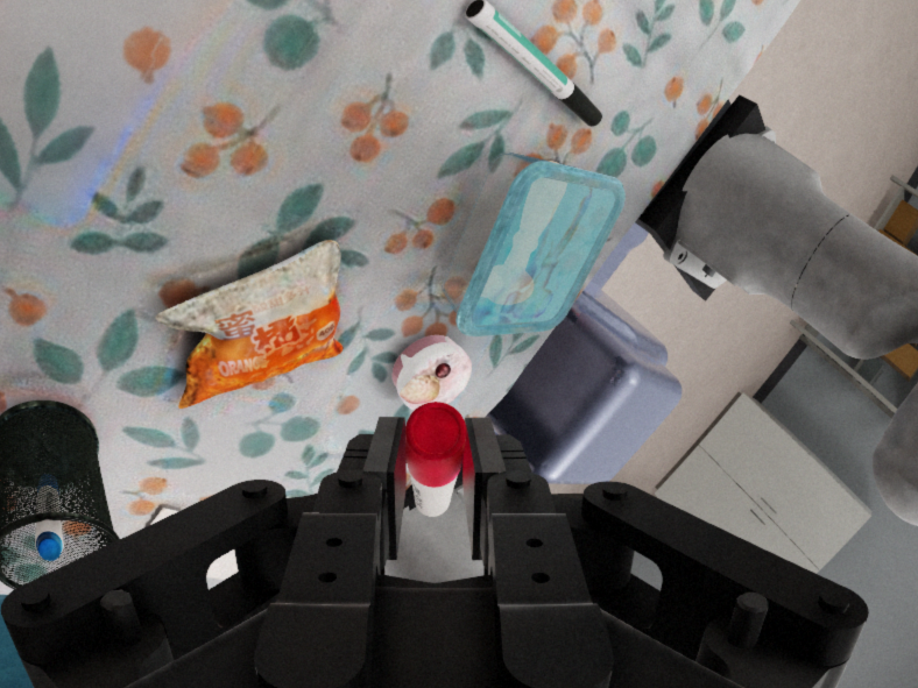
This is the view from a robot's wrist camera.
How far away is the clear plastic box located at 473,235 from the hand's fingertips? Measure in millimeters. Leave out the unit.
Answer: 289
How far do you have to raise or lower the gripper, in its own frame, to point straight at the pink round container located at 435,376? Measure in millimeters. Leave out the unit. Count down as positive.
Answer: +69
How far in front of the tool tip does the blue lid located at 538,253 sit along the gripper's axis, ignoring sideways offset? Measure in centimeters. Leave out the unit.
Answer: 28.9
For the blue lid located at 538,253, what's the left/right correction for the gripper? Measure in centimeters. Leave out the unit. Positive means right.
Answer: +7.5
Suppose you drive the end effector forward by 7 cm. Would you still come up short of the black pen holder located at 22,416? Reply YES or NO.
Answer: YES.
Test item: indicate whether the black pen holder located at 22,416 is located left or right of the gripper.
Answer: left
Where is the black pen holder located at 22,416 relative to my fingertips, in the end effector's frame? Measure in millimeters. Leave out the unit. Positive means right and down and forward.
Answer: -269, +52, +159
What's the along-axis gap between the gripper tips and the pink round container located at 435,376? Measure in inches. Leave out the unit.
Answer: 12.5
